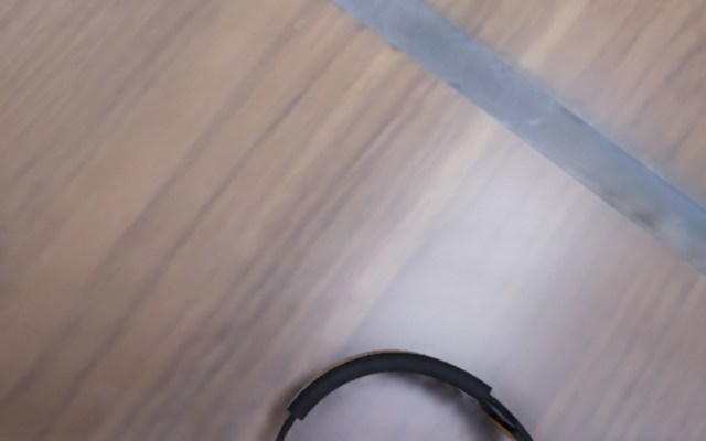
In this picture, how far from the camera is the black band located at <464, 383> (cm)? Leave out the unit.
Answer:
14.0
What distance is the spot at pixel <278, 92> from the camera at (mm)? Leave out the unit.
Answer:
176
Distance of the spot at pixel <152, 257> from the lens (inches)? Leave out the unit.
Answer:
6.5
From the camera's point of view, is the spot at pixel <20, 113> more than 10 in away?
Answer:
No.
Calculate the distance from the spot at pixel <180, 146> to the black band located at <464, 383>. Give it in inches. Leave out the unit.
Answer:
4.2
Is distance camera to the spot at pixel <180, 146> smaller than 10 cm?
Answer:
No.
